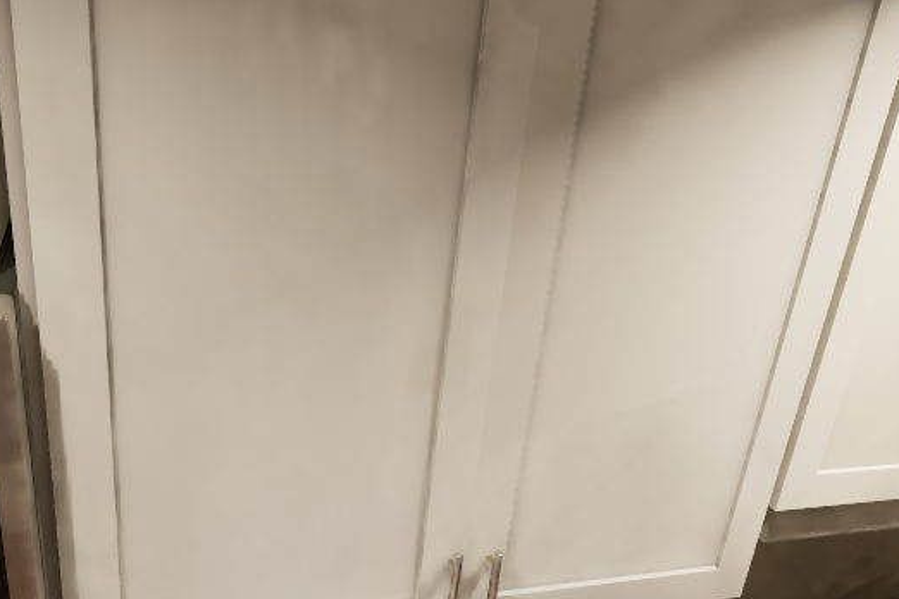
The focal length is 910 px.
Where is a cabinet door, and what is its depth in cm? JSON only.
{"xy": [202, 346], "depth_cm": 90.1}
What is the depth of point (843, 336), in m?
1.193
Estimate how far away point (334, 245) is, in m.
0.903
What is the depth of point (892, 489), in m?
1.374
